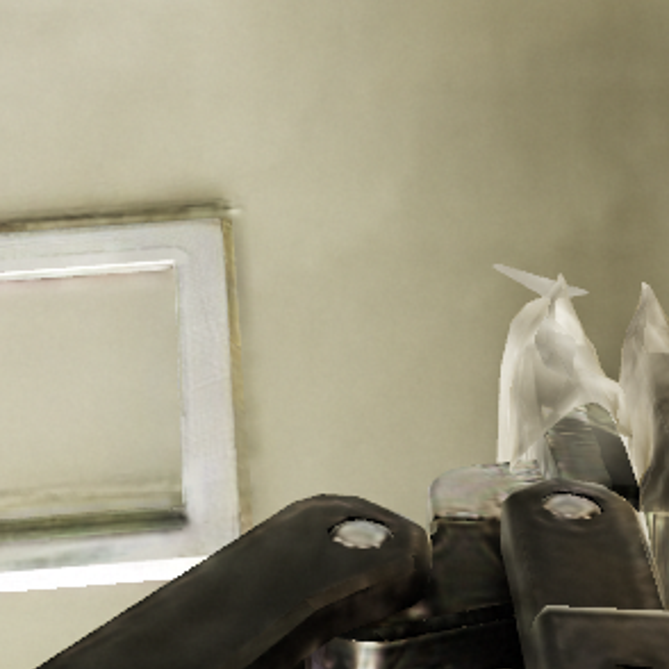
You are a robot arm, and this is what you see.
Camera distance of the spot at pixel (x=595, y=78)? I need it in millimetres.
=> 225 millimeters.
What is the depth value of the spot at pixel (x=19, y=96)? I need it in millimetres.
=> 221 millimeters, roughly.
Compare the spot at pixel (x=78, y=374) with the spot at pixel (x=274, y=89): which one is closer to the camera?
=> The spot at pixel (x=78, y=374) is closest.
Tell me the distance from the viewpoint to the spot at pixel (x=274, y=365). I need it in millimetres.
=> Its depth is about 193 millimeters.
